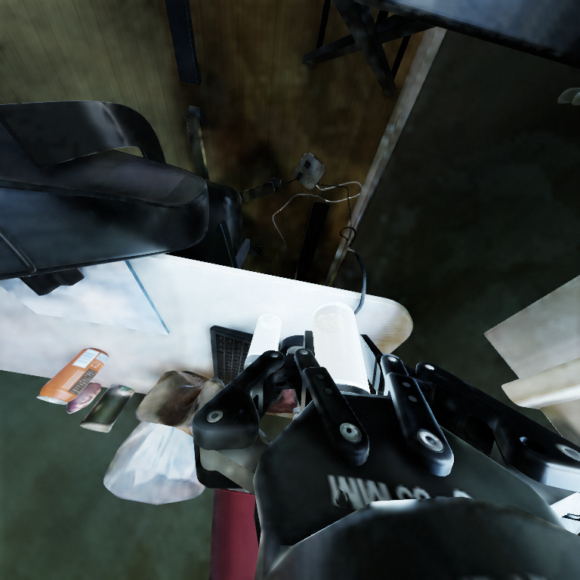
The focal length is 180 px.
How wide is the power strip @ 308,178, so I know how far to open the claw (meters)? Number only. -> 0.104
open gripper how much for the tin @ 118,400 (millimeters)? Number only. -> 91
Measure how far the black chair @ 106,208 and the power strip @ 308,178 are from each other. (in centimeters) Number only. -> 78.3
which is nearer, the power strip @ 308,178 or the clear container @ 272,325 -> clear container
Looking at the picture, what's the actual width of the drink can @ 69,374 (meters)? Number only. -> 0.069
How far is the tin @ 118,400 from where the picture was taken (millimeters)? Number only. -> 676
